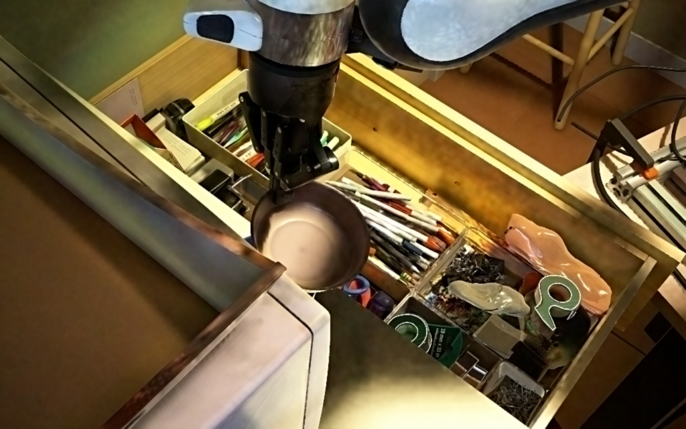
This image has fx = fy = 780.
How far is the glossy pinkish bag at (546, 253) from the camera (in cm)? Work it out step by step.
Actual span: about 17.7 cm
Opposite edges: (507, 223), (610, 302)
Span in the image = sqrt((610 - 507)^2 + (302 - 223)^2) = 130 px
Depth = focal length * actual span / span in the image = 780 * 17.7 / 130 = 106.2 cm
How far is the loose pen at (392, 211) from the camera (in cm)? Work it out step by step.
Actual span: about 12.6 cm
Opposite edges: (360, 197), (437, 231)
Span in the image = sqrt((437 - 360)^2 + (231 - 197)^2) = 84 px
Depth = focal length * actual span / span in the image = 780 * 12.6 / 84 = 117.0 cm
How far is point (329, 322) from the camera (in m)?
0.545
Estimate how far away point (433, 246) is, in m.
1.152
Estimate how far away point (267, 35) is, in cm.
59.3
